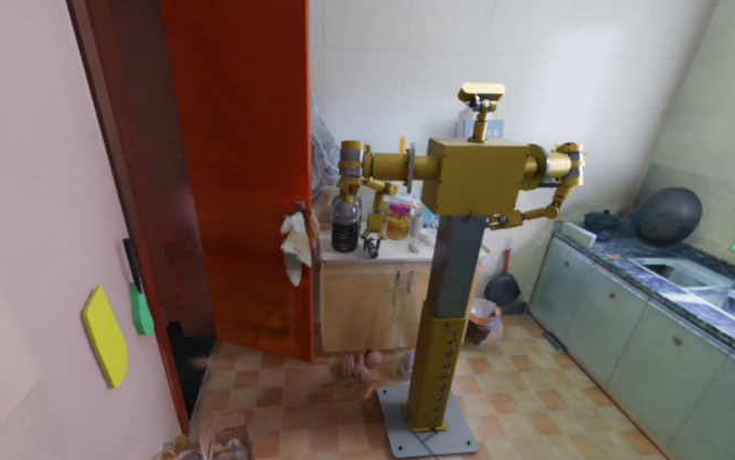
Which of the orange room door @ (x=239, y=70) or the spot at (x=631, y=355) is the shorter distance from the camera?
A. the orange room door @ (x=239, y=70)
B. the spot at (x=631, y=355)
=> A
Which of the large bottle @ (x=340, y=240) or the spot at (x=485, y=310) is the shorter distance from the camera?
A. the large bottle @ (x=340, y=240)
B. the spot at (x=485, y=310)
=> A
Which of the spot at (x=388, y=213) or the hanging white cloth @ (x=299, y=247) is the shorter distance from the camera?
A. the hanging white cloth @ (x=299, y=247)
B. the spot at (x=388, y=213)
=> A
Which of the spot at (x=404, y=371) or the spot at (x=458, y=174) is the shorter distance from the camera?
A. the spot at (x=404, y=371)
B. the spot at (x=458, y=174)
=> B
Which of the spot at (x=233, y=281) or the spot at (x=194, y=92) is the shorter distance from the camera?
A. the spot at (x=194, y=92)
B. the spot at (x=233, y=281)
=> A
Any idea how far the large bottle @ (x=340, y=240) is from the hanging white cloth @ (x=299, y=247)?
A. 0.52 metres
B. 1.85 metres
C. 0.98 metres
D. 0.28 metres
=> D
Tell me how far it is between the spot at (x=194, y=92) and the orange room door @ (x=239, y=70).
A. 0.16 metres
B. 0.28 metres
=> B
